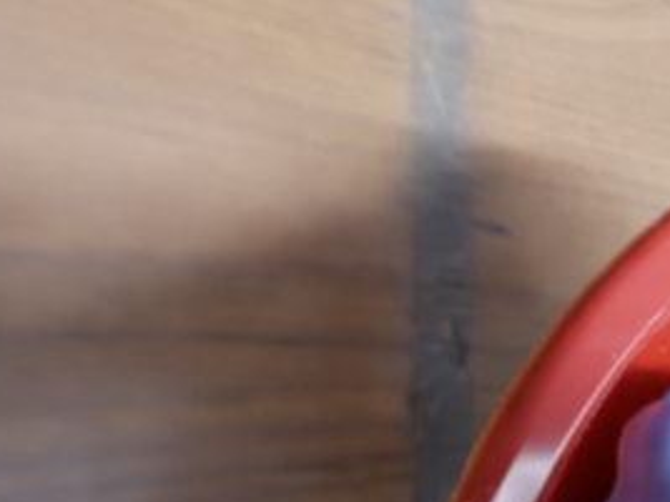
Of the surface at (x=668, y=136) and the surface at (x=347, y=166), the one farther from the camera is the surface at (x=668, y=136).
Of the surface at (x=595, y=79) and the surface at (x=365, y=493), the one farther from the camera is the surface at (x=595, y=79).
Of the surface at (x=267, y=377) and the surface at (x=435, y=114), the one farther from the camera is the surface at (x=435, y=114).
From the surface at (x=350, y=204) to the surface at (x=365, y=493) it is 6.5 centimetres.
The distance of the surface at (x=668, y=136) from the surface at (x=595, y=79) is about 4.1 centimetres.
